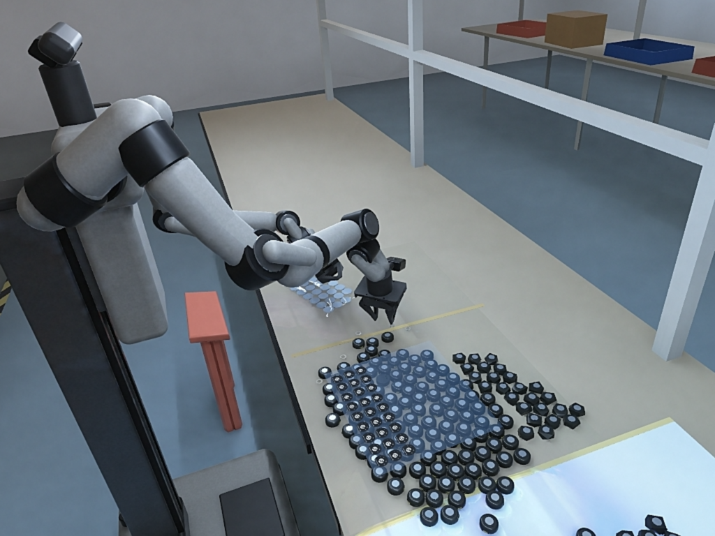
viewer distance to the red stool seen at x=200, y=326: 1.8 m
the transparent blue sheet seen at x=417, y=404 ↔ the red stool seen at x=200, y=326 distance: 1.0 m
